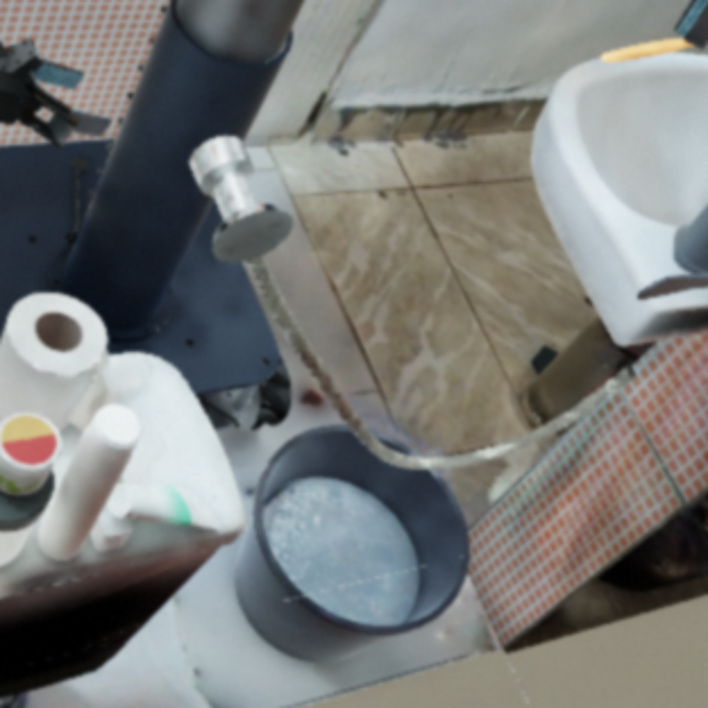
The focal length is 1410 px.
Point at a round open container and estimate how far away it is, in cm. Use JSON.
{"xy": [330, 479], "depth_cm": 231.4}
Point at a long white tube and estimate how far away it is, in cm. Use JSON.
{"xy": [100, 477], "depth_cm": 118.8}
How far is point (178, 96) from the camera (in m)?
1.726
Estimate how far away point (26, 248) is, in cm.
214.6
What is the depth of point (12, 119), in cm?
149.2
